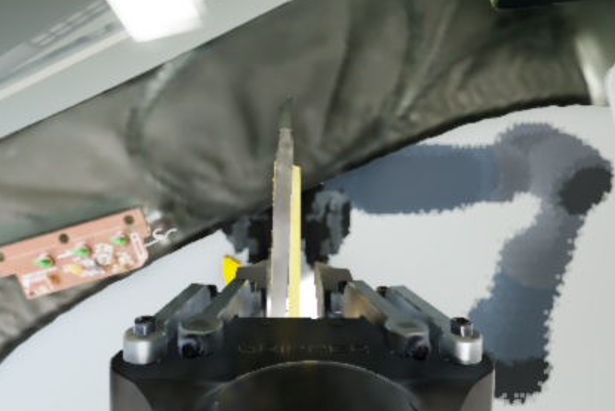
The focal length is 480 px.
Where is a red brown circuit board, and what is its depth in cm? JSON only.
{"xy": [48, 267], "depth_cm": 22.1}
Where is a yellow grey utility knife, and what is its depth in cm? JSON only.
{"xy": [289, 261], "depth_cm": 22.6}
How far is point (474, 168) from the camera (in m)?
0.235
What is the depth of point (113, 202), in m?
0.224
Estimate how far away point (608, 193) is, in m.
0.239
